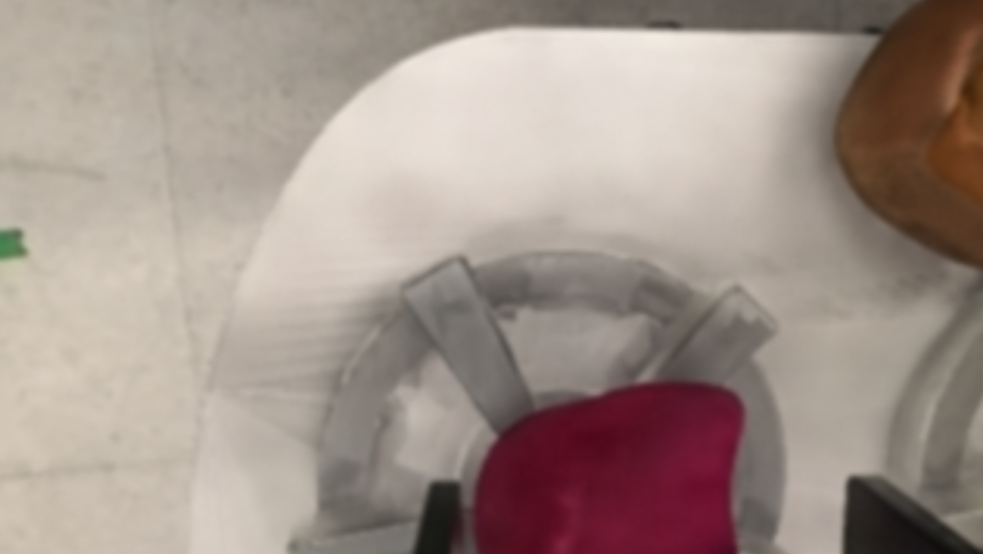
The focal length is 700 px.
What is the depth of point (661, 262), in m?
0.200
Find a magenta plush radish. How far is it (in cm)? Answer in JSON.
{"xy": [617, 515], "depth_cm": 14.5}
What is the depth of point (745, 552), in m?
0.186
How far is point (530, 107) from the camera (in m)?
0.191
